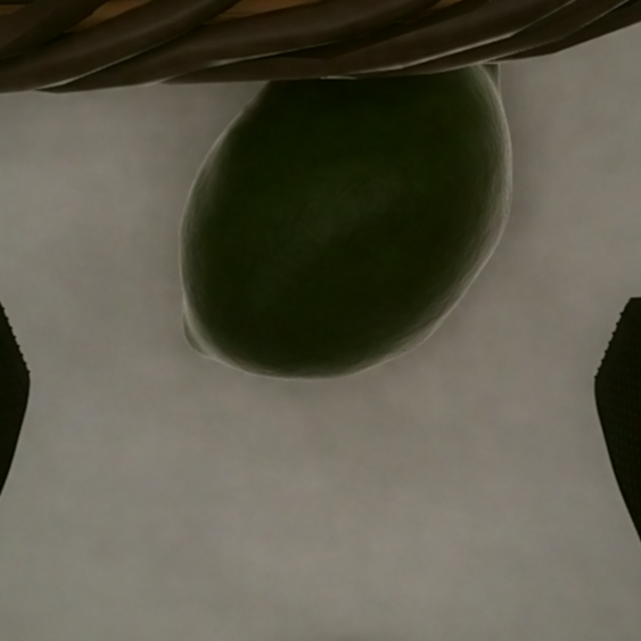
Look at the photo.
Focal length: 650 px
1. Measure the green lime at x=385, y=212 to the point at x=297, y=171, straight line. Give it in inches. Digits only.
0.6
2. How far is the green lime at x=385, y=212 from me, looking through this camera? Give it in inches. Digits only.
3.7
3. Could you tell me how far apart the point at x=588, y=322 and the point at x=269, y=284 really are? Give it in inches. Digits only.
3.6
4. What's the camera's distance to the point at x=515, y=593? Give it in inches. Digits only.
7.0
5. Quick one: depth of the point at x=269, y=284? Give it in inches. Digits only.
4.0
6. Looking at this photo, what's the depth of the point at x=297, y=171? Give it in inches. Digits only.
3.7
